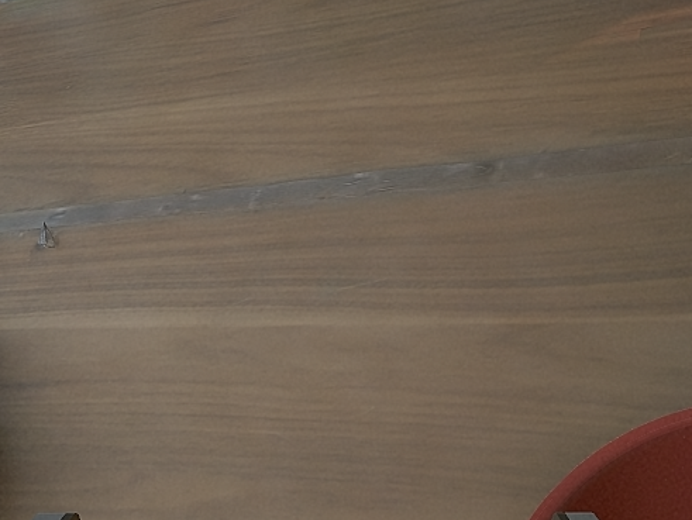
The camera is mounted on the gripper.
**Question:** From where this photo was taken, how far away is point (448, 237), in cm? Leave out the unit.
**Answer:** 46.5

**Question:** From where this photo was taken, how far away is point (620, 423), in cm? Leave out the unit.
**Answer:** 37.1

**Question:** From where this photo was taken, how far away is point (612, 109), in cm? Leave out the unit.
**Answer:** 47.6

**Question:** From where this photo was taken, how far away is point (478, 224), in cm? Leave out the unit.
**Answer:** 46.3

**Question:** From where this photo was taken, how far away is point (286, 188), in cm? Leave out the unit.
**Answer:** 53.6

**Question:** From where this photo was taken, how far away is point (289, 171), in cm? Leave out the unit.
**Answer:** 54.5

